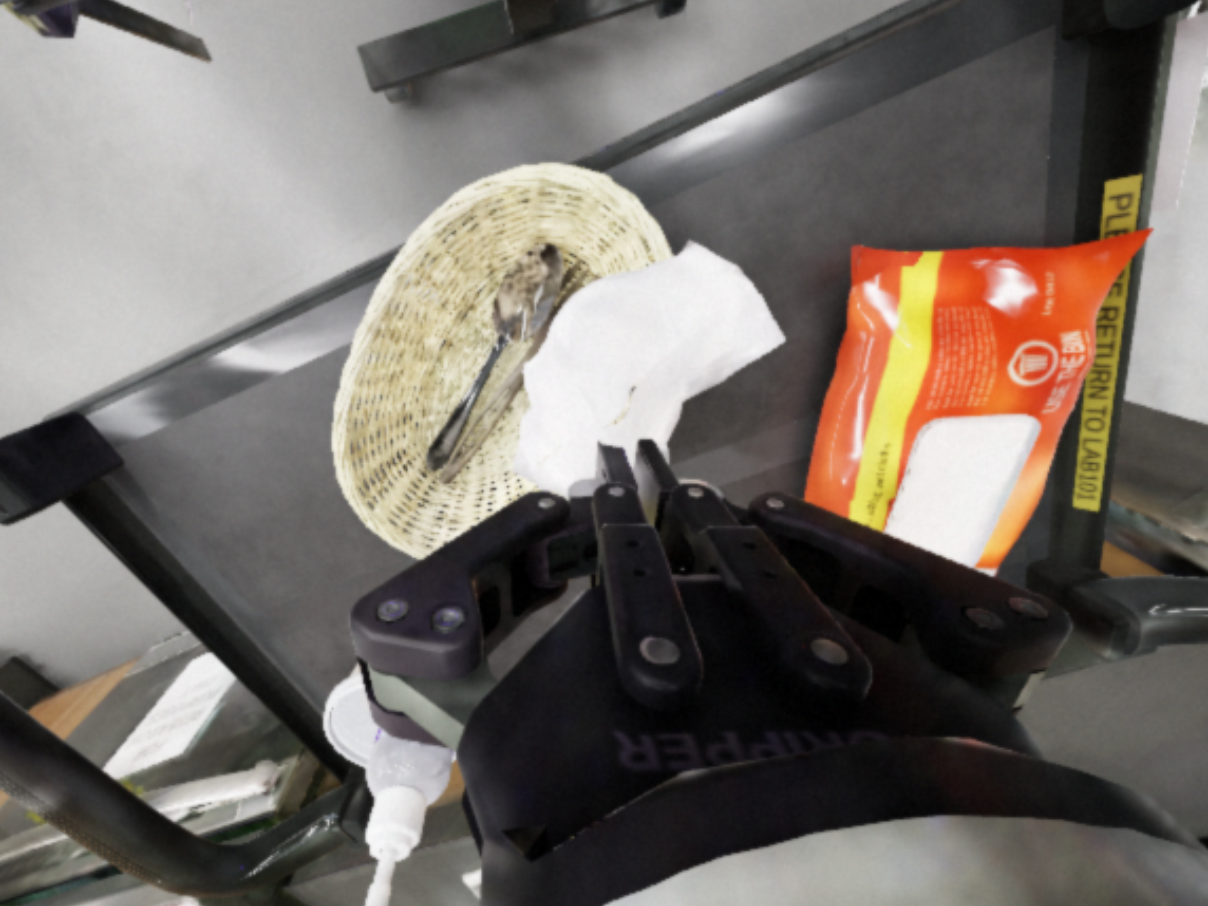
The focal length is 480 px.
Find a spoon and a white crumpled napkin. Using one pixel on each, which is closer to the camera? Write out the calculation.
Spoon: at (520, 311), depth: about 28.7 cm
White crumpled napkin: at (725, 317), depth: about 15.5 cm
Comparison: 15.5 < 28.7
Answer: white crumpled napkin
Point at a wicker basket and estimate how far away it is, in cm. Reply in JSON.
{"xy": [605, 231], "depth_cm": 24.5}
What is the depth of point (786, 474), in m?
0.346
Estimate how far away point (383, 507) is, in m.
0.306
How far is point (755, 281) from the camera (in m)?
0.288
